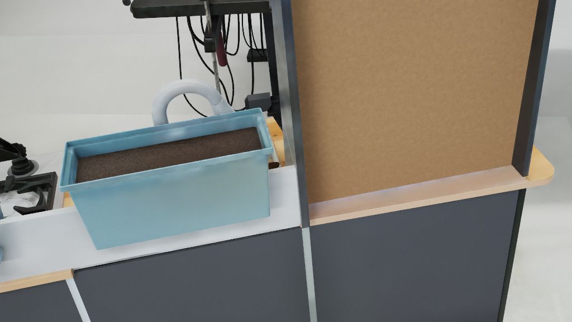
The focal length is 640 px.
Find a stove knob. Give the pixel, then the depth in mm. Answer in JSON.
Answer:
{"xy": [24, 165], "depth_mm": 1037}

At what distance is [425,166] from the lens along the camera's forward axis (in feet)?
3.11

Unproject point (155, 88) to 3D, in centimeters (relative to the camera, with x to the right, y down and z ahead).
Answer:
(-49.8, -27.7, 243.7)

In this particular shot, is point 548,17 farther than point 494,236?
No

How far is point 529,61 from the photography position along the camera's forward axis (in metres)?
0.87

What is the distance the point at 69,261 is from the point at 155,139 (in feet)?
0.68

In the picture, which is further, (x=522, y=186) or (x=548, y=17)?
(x=522, y=186)

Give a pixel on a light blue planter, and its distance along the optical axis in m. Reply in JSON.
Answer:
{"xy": [134, 176], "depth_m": 0.762}

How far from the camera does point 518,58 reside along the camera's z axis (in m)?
0.86

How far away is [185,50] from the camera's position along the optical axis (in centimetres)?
267.0

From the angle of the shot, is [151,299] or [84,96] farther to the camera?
[84,96]

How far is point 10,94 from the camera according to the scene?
2491 millimetres

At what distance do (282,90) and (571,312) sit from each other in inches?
39.25

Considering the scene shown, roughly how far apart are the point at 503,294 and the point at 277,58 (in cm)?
60.1

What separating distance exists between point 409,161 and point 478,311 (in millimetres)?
356

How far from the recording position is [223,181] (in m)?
0.80

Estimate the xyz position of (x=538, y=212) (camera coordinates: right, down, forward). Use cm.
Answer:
(67.7, 13.9, 172.2)

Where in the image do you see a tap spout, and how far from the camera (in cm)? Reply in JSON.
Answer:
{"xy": [194, 84], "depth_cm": 83.0}

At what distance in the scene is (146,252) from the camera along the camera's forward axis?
889 mm

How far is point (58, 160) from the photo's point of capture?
41.95 inches
